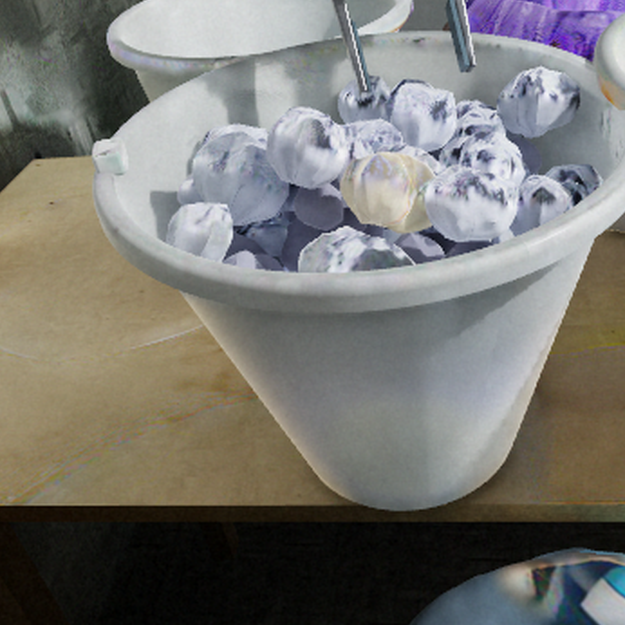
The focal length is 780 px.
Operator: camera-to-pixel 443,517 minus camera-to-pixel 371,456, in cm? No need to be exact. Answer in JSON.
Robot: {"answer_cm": 7}
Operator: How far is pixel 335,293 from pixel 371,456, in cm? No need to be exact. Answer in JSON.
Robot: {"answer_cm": 17}
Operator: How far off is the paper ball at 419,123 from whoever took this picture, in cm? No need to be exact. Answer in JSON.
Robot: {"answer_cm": 46}
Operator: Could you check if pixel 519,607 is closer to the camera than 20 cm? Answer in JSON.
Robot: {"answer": false}
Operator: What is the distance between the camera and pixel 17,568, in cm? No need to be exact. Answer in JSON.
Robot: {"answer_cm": 81}
